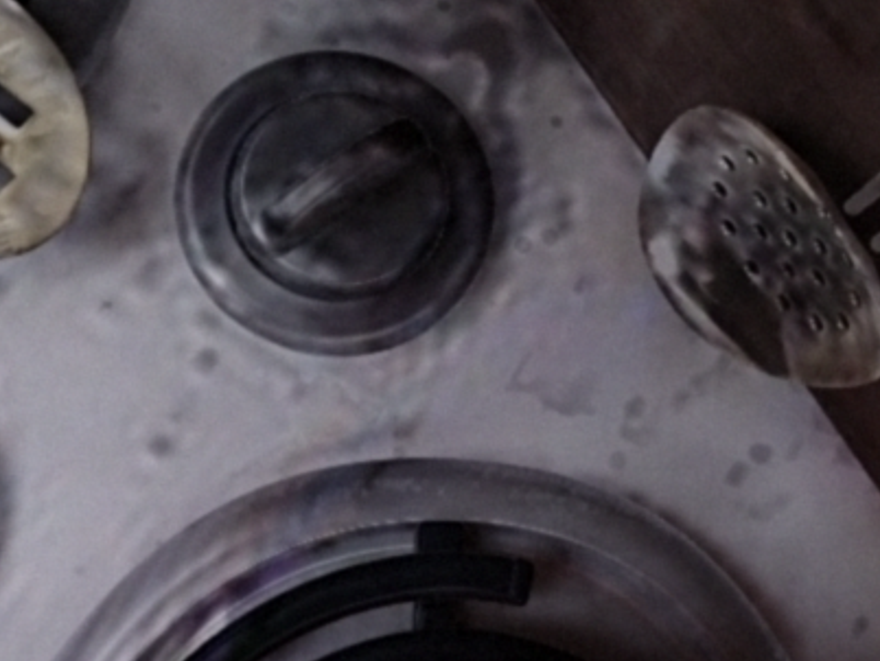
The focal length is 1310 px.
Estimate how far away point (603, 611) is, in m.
0.213
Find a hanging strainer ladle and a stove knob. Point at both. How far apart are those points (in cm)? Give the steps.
Hanging strainer ladle: at (684, 250), depth ≈ 20.6 cm
Stove knob: at (351, 219), depth ≈ 21.3 cm
Difference across the image ≈ 5.4 cm
Depth difference = 21.3 − 20.6 = 0.7 cm
Straight-line distance = √(difference across the image² + depth difference²) = √(5.4² + 0.7²) = 5.4 cm
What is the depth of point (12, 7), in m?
0.198
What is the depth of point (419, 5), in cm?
23.5
